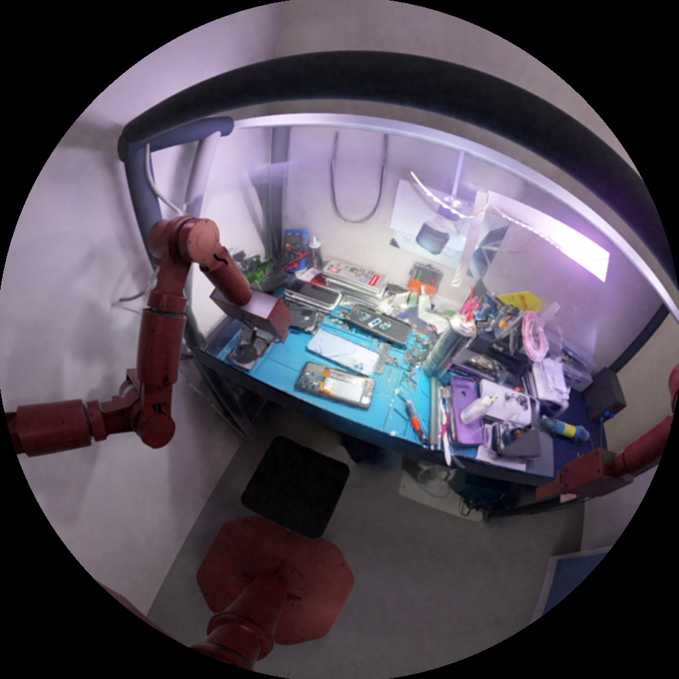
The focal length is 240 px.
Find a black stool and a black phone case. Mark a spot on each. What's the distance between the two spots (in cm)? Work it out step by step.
Black stool: pixel (302, 482), depth ≈ 68.4 cm
Black phone case: pixel (394, 335), depth ≈ 59.9 cm
Difference in the image plane ≈ 55.4 cm
Depth difference = 68.4 - 59.9 = 8.5 cm
Straight-line distance = sqrt(difference in the image plane^2 + depth difference^2) = sqrt(55.4^2 + 8.5^2) = 56.0 cm
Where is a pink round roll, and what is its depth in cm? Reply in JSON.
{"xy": [537, 335], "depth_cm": 45.3}
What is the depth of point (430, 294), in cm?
69.0
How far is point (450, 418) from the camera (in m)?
0.46
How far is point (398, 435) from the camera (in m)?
0.44
